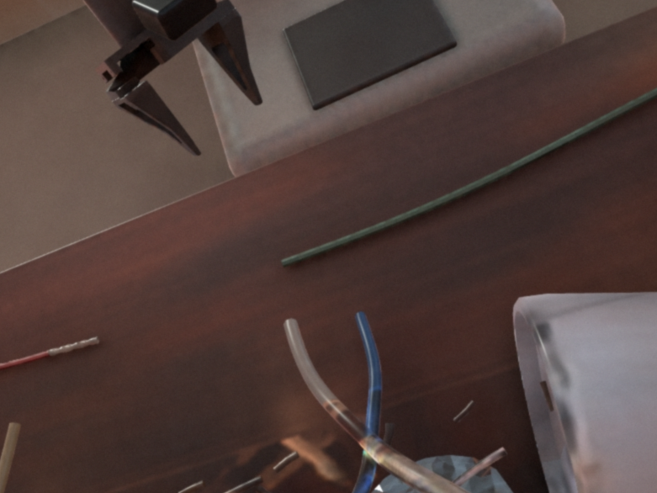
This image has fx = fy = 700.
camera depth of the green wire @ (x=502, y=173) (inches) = 7.3
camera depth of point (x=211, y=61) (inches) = 39.0
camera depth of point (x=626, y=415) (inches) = 4.3
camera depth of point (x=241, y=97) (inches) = 37.3
